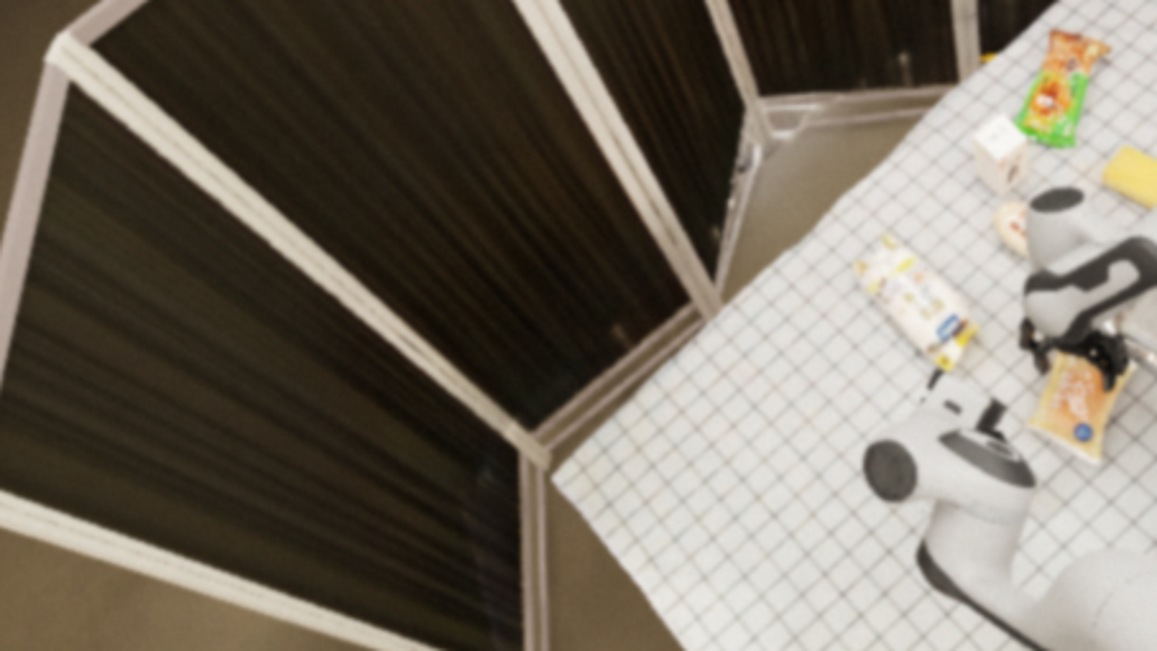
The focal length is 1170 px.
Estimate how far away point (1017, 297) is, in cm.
188.5
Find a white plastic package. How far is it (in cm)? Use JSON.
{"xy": [948, 325], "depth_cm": 185.8}
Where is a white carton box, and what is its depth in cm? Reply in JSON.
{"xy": [1002, 162], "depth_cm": 188.2}
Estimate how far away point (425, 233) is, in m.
2.015
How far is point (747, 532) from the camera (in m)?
1.849
